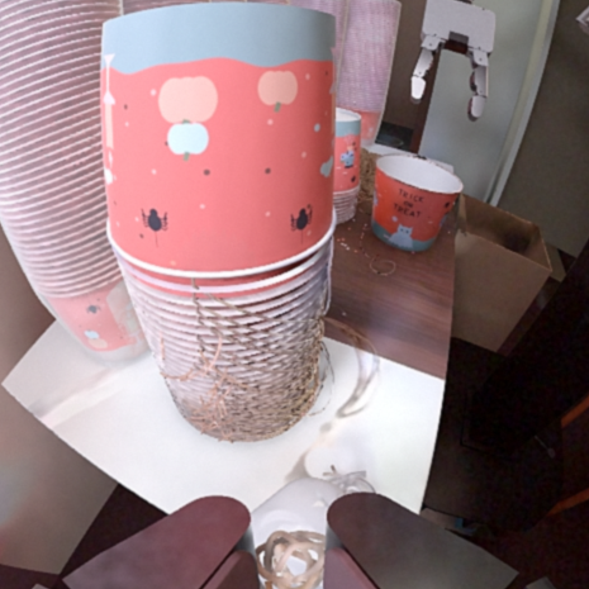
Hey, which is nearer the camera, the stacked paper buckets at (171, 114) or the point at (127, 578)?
The point at (127, 578)
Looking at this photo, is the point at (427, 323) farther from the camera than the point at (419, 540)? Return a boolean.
True
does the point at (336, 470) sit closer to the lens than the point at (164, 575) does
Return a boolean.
False
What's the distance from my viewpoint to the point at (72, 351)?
400 millimetres
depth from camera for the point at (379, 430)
354 millimetres
